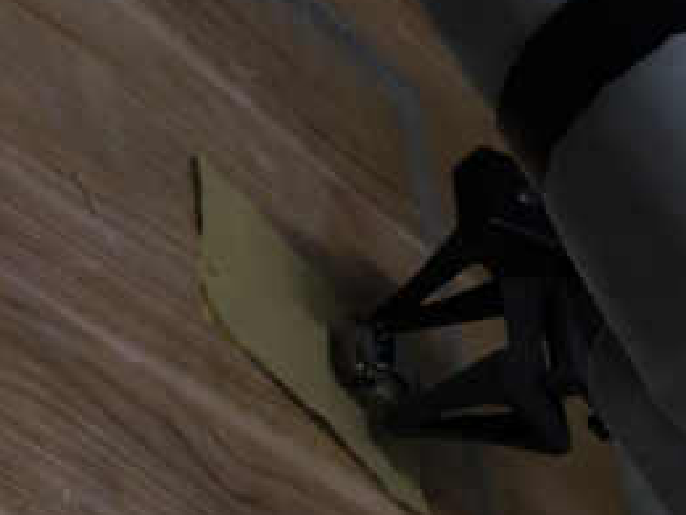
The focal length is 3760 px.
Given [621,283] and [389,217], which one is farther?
[389,217]

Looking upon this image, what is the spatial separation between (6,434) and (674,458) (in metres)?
0.618

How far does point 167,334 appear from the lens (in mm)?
1507

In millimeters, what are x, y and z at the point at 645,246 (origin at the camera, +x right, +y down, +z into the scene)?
(59, -2, 737)

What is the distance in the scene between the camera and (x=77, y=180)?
1474 millimetres

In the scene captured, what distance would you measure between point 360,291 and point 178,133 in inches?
6.93

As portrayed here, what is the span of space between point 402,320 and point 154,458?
0.840ft

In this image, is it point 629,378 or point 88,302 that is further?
point 88,302

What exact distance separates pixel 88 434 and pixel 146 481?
44 mm

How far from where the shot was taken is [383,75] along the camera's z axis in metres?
1.860

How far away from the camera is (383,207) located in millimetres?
1797

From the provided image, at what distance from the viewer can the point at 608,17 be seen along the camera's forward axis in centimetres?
75.5

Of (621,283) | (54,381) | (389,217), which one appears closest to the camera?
(621,283)

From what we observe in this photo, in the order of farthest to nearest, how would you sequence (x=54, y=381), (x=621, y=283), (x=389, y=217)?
(x=389, y=217) > (x=54, y=381) > (x=621, y=283)

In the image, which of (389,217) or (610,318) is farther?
(389,217)

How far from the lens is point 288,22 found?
175.7 centimetres

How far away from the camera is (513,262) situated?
1572mm

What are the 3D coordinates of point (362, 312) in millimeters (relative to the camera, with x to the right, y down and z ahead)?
(9, 25, 1723)

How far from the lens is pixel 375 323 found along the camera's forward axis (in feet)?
5.452

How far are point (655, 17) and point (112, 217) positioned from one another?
29.83 inches

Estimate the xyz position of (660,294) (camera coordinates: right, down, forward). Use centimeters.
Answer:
(6.2, 0.7, 73.3)

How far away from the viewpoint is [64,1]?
1520mm

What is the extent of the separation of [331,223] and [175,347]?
22.7 centimetres
